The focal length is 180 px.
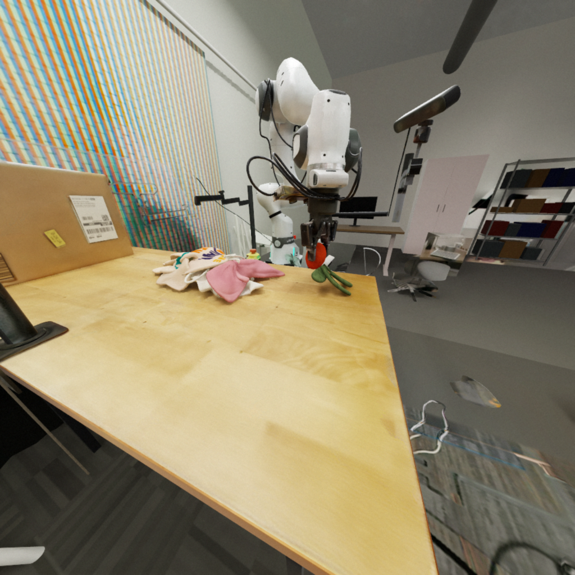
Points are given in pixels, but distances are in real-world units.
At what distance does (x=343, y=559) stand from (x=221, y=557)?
0.918 m

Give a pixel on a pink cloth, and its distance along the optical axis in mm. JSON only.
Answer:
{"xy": [231, 278], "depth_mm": 454}

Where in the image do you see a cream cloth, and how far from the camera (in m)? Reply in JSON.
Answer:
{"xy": [203, 258], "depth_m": 0.521}

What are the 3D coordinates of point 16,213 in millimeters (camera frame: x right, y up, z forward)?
(-757, 206, 507)

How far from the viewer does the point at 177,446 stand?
0.179 metres

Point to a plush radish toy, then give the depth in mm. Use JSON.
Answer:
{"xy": [322, 276], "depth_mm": 472}

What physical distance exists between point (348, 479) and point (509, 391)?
1.764m

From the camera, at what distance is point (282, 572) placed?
590mm

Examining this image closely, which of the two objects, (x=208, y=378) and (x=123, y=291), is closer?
(x=208, y=378)

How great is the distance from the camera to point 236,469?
0.164 meters

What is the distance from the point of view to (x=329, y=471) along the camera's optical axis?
163 mm

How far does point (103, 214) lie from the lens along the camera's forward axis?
69.3 centimetres

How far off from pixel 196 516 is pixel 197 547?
0.076 m

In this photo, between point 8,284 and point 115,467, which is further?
point 115,467

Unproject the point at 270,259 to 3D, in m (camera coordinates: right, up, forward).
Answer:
(-0.100, 0.161, 1.056)

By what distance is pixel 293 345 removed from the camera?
30.8cm

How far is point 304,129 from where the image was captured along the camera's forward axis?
41.5 centimetres

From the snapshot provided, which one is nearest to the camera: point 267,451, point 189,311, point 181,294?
point 267,451

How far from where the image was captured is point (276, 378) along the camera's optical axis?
0.819 ft

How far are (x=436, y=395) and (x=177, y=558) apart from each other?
1.423 m
